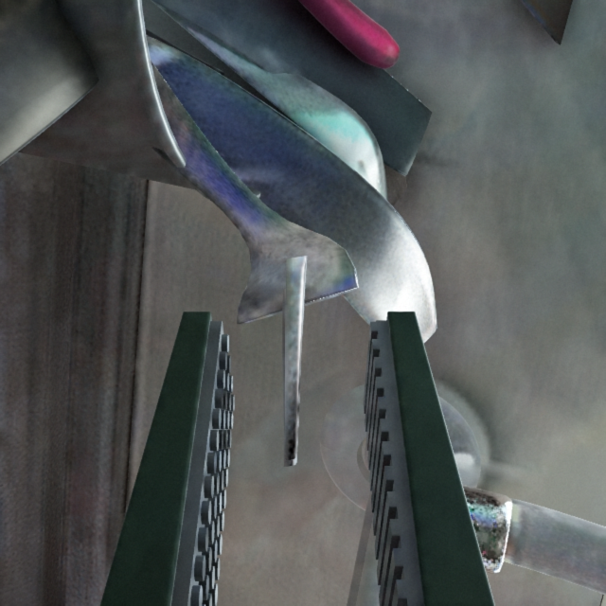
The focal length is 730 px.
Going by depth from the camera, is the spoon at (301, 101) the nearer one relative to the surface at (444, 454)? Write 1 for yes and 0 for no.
0
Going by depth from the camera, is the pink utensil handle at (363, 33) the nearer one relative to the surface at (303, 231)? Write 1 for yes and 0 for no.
0
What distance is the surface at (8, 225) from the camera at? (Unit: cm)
The surface at (8, 225) sits about 25.3 centimetres away.
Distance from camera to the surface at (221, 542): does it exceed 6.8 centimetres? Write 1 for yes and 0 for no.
1
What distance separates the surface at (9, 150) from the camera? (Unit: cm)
Roughly 11.5 centimetres.
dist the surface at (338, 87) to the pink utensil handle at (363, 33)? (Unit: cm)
About 1.5 centimetres.
